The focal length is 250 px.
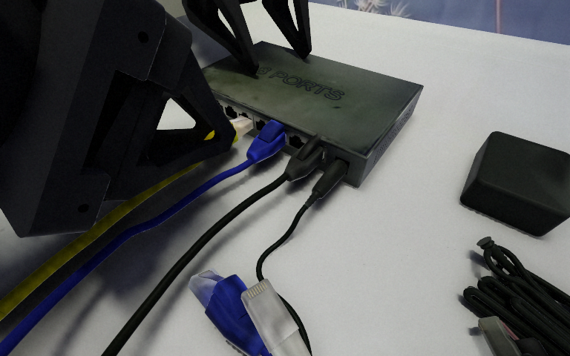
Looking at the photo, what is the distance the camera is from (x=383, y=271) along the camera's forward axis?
0.119 meters

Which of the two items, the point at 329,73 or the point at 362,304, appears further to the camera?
the point at 329,73

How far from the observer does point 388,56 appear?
0.284 metres

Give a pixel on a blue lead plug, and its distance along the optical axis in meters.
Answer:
(213, 291), 0.098 meters

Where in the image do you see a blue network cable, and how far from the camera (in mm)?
(16, 334), 78 mm

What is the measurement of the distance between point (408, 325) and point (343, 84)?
155 millimetres

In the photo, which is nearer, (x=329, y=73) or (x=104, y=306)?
(x=104, y=306)

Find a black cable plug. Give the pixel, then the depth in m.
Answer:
(307,158), 0.142 m

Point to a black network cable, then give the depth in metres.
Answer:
[156,295], 0.095 metres

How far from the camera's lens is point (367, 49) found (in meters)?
0.299

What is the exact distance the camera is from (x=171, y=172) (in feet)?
0.395

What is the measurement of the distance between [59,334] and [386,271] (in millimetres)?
140

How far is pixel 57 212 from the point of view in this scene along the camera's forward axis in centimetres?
6.1

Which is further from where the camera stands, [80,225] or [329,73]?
[329,73]

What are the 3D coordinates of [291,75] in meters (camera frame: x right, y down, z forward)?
(0.005, -0.081, 0.200)

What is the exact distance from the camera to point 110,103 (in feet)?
0.287

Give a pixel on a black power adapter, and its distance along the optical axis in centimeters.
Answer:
(527, 176), 13.0 centimeters

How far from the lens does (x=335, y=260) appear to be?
0.122 m

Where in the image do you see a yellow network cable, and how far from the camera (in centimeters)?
(25, 288), 10.4 centimeters

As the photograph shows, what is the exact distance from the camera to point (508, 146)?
147mm

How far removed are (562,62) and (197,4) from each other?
0.370 meters

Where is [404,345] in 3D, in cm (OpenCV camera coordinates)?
(4.6, 6.5, 9.8)

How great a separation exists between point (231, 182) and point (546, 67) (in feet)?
1.118
